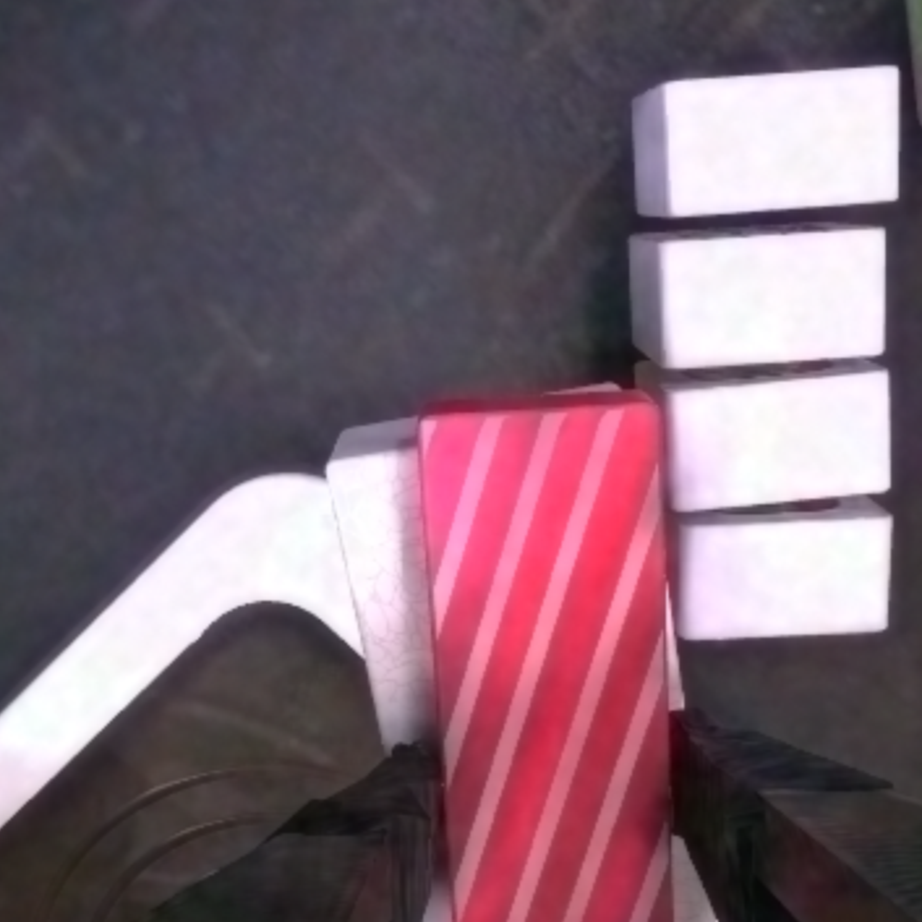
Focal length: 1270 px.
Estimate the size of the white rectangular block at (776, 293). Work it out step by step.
True span ≈ 4.5 cm
Edges: (632, 303), (884, 287)
Span in pixels = sqrt((884 - 632)^2 + (303 - 287)^2) = 253 px
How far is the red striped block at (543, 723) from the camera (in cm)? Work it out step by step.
True span ≈ 2.5 cm
Edges: (439, 731), (668, 714)
Span in pixels = sqrt((668 - 439)^2 + (731 - 714)^2) = 230 px
Distance = focal length * true span / span in pixels = 1270 * 2.5 / 230 = 13.8 cm
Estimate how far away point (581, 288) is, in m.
0.237
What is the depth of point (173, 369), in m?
0.237
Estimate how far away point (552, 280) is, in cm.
23.7
